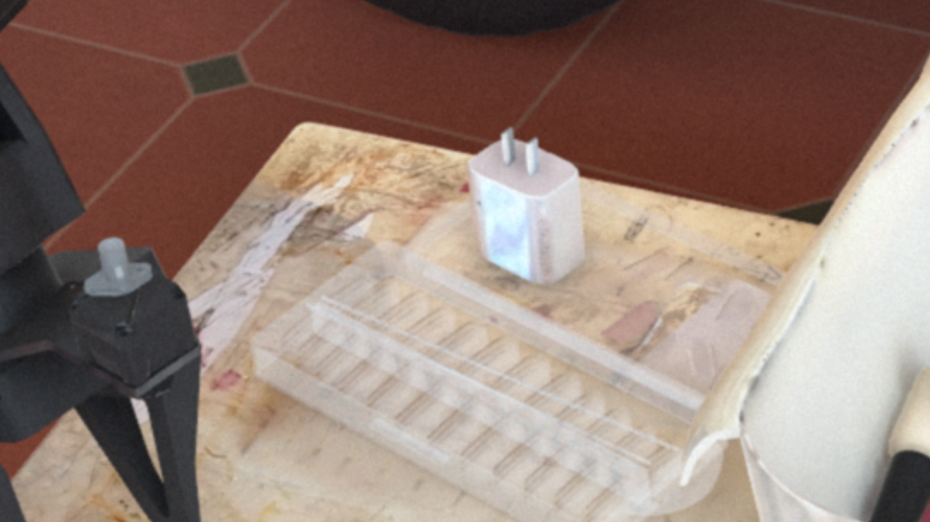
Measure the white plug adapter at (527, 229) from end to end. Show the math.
Physical span ~ 5.6 cm
Endpoints: (520, 140), (532, 281)
Span in the image = sqrt((532 - 520)**2 + (281 - 140)**2) = 142 px
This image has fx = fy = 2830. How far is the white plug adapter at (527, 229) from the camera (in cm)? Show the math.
Depth = focal length * physical span / span in the image = 2830 * 5.6 / 142 = 111.6 cm
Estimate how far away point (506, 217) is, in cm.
110.6
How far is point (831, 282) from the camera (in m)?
0.915
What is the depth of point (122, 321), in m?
0.792
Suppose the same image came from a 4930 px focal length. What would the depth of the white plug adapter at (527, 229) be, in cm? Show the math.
Depth = focal length * physical span / span in the image = 4930 * 5.6 / 142 = 194.4 cm
